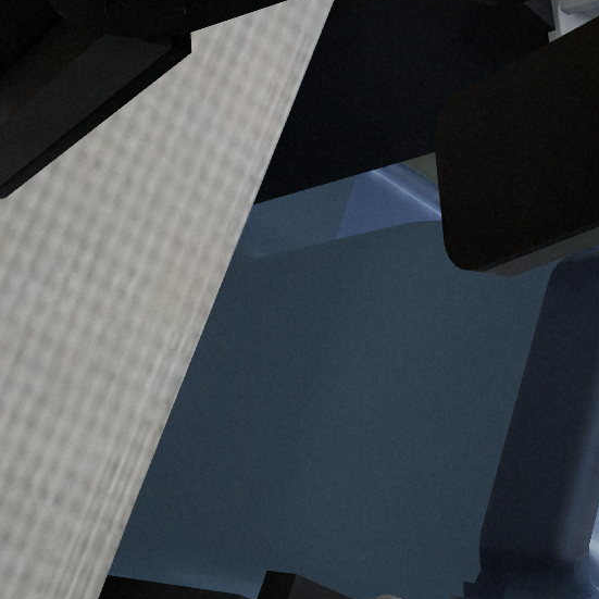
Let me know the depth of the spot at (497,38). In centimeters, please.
Maybe 77.9 centimeters.
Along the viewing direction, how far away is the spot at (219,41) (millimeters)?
About 627 millimeters.
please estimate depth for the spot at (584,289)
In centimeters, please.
Approximately 78.8 centimeters.
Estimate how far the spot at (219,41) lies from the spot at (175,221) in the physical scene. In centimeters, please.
Straight line: 9.0 centimeters.
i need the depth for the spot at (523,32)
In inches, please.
It's 29.0 inches away.
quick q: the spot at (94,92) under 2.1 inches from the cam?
nope
